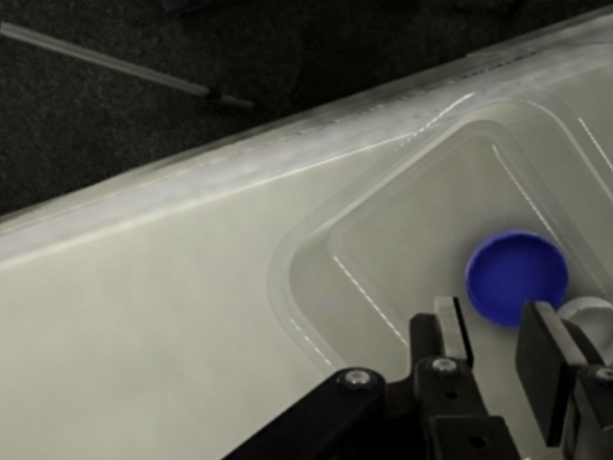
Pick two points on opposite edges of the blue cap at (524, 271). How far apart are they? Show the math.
Physical size ~ 4.0 cm
Opposite edges: (469, 298), (561, 254)
Apparent size = sqrt((561 - 469)**2 + (298 - 254)**2) = 102 px
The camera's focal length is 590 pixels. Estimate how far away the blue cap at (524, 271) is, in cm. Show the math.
Depth = focal length * physical size / apparent size = 590 * 4.0 / 102 = 23.1 cm
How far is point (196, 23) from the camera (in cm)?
107.3
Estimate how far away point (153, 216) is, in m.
0.252
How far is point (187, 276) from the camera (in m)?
0.259
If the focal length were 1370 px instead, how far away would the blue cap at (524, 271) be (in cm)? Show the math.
Depth = focal length * physical size / apparent size = 1370 * 4.0 / 102 = 53.7 cm
